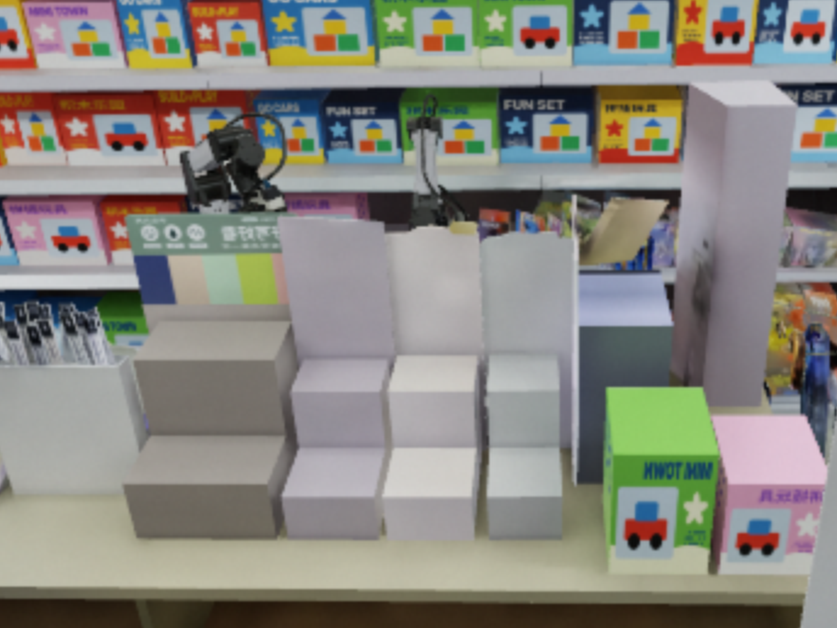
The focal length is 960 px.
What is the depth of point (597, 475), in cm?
186.8
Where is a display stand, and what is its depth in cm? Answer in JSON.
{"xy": [529, 368], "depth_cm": 182.2}
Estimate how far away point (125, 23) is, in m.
2.831
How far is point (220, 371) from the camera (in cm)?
174.8
